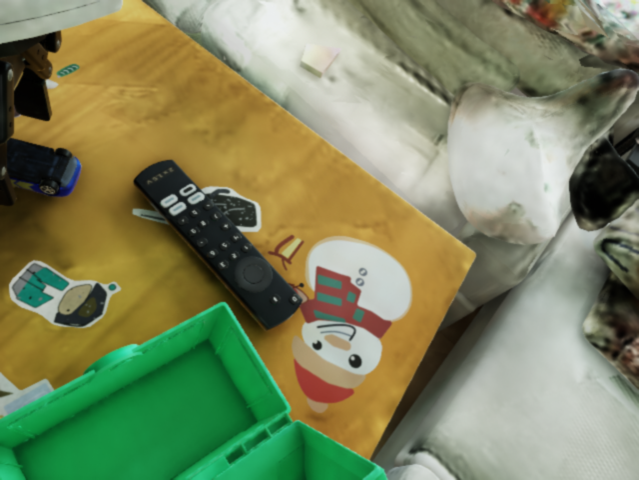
how far away is the toy car seen at 39,160 from the camera in this shot
(A) 7.9cm (B) 16.4cm (C) 34.3cm (D) 71.5cm
C
how far away is the spot at pixel 97,409 from the camera in this shot
(A) 30.3cm (B) 17.2cm (C) 53.6cm (D) 9.7cm
A
how far away is the white pillow seen at 521,136 from the camera in this shot
(A) 109.8cm (B) 208.1cm
A
how far away is the black remote control seen at 180,197 from the camera in this shot
(A) 26.3cm (B) 37.3cm
B
how far away is the small pale block seen at 311,59 from the camera in this shot
(A) 193.0cm (B) 125.1cm (C) 297.6cm (D) 81.1cm
B
